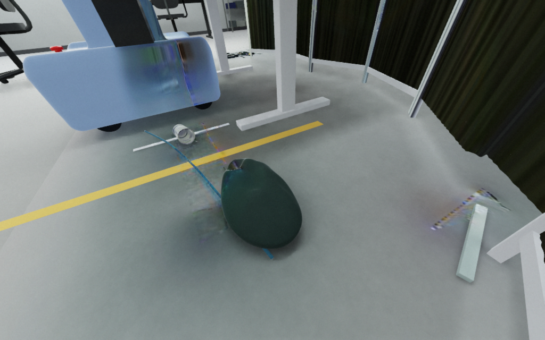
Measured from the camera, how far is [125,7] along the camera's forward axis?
0.683 metres

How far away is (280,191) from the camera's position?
446 millimetres

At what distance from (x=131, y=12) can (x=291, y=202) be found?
3.031 ft

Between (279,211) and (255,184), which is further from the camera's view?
(255,184)

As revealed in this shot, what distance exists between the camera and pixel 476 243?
40.9cm

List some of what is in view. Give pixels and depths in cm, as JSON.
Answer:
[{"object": "long pale rectangular block", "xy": [466, 262], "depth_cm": 38.0}, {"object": "cup", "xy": [186, 137], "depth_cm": 85.6}]

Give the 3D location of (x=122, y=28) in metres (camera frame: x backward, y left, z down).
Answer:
(-0.710, 0.577, -0.547)

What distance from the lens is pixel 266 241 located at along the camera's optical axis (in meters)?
0.403

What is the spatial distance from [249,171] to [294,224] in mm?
179

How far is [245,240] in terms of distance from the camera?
42.0 centimetres

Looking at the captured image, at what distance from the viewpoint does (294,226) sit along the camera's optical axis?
0.420 meters

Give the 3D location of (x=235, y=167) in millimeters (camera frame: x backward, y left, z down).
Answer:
(-536, 108, -9)

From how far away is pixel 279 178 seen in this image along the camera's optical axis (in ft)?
1.603

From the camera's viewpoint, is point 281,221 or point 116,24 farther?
point 116,24

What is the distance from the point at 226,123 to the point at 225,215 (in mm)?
617

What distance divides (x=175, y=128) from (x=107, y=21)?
43.2 cm

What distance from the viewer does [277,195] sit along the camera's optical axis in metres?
0.438

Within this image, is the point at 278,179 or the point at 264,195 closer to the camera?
the point at 264,195
